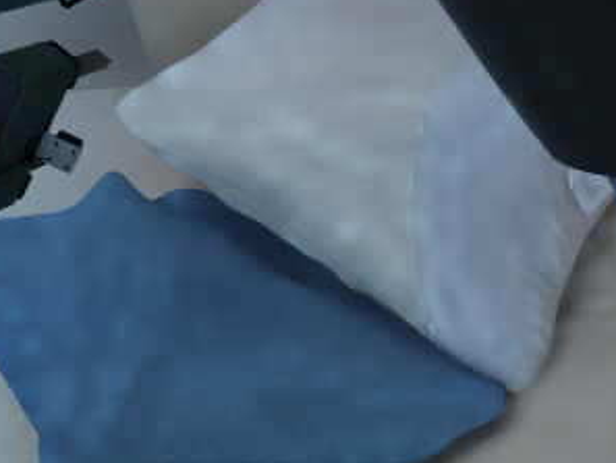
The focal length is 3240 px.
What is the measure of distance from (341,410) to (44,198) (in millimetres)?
572

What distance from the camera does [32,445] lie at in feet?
9.650

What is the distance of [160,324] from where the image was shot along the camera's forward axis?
9.197 ft

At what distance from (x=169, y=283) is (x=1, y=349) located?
0.195 m

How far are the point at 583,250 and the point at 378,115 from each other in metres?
0.250

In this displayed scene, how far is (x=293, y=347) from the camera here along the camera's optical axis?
9.218 ft

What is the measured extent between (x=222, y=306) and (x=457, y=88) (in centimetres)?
28.3

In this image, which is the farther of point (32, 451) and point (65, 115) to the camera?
point (65, 115)

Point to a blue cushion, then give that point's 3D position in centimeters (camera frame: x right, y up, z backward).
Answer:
[88,324], at (-19.1, -8.1, -281.4)

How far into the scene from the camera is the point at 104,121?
3.336 meters

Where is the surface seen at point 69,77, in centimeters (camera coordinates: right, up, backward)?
(-19.7, 12.7, -267.8)

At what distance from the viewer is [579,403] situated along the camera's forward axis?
2780 millimetres

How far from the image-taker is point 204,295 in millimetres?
2830

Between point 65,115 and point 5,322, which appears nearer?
point 5,322

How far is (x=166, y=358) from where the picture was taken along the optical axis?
278.1cm

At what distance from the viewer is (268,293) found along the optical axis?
2849mm

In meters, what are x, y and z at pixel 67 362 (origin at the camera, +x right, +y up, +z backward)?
(-0.207, -0.112, -2.791)
